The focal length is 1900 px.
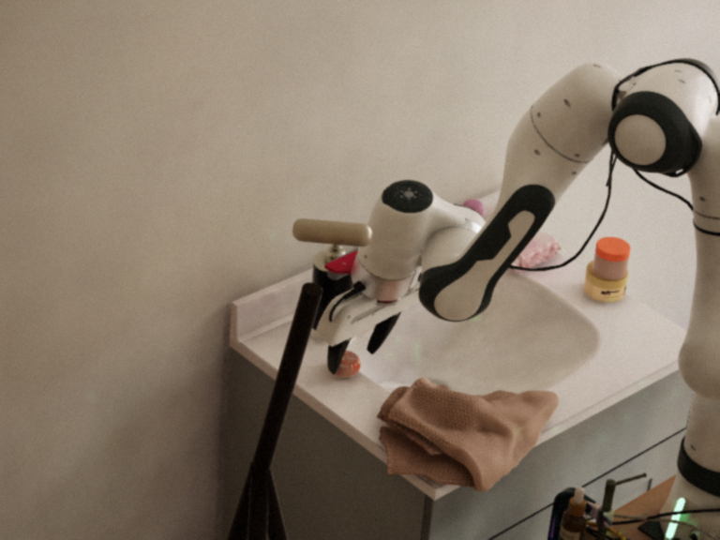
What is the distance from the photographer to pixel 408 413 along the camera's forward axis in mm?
2734

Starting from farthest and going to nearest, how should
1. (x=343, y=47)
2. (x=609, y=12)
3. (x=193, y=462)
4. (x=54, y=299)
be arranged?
(x=609, y=12) → (x=193, y=462) → (x=343, y=47) → (x=54, y=299)

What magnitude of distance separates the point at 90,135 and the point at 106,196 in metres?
0.109

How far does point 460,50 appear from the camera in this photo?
3049 millimetres

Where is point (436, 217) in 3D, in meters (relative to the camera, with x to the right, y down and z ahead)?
(0.107, -0.073, 2.671)

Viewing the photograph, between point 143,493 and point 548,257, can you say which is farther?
point 548,257

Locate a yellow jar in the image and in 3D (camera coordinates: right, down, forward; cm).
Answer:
[607, 293], at (40.5, 3.9, 311.6)

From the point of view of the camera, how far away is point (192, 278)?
285.2 centimetres

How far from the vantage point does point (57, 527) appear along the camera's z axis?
9.502 feet

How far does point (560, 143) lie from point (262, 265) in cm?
62.0

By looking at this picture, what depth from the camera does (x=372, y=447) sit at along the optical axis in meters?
2.775

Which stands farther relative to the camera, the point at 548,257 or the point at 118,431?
the point at 548,257

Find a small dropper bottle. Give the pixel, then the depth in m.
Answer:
(573, 517), 2.626 m

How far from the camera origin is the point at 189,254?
2.823m

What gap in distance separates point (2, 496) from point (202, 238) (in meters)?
0.478

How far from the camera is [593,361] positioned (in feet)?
9.793

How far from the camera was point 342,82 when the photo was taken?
288.5cm

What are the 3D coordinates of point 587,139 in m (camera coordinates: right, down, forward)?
(0.300, -0.173, 2.511)

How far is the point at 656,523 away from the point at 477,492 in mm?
262
